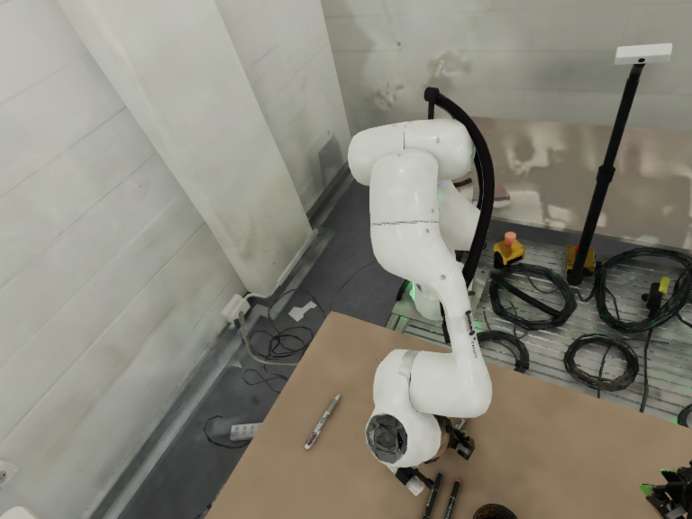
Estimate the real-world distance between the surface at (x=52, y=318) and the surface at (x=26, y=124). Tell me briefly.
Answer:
~0.67 m
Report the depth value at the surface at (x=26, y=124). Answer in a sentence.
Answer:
It's 1.33 m away.
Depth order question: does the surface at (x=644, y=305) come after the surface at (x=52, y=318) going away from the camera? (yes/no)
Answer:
No.
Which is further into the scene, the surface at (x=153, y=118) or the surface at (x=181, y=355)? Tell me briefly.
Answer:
Farther: the surface at (x=181, y=355)
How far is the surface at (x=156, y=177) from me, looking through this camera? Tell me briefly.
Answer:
Estimated at 1.79 m.
